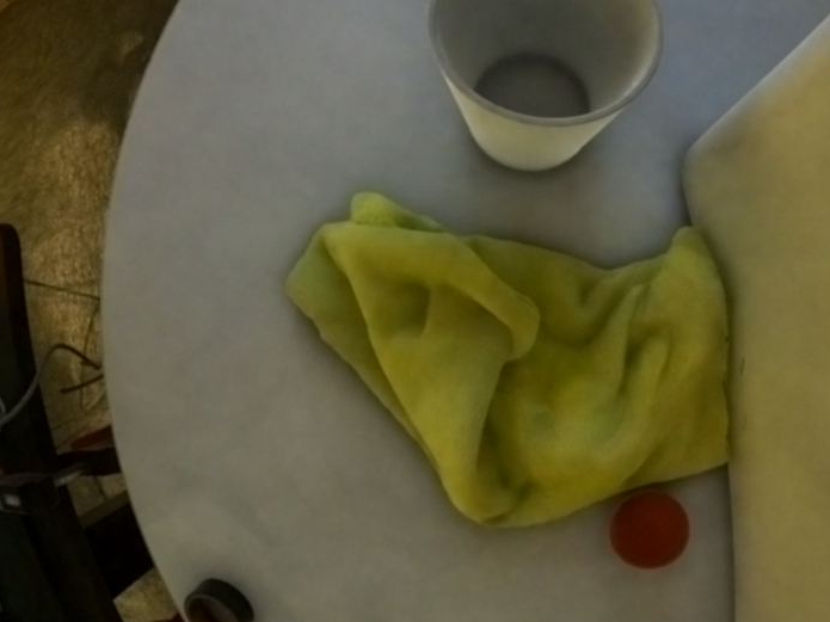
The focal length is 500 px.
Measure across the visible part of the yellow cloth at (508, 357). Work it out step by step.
Real size ~ 14.7 cm
Endpoints: (491, 527), (521, 243)
Size in pixels = sqrt((521 - 491)**2 + (527 - 243)**2) = 286 px
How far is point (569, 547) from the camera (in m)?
0.27
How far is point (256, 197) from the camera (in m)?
0.27
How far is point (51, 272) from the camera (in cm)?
102.8
